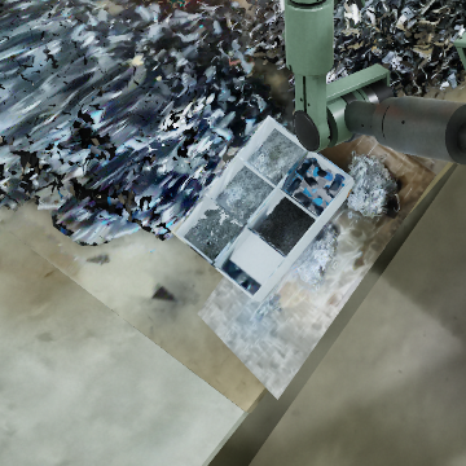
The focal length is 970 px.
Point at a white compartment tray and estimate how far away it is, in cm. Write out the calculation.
Location: (254, 277)
Edge pixels: (224, 173), (309, 244)
Size in pixels = sqrt((309 - 224)^2 + (244 - 173)^2) = 111 px
Actual size: about 18.1 cm
Depth = focal length * actual size / size in pixels = 970 * 18.1 / 111 = 158.2 cm
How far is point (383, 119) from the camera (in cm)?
123.1
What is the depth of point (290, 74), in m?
1.581
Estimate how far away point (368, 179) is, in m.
1.515
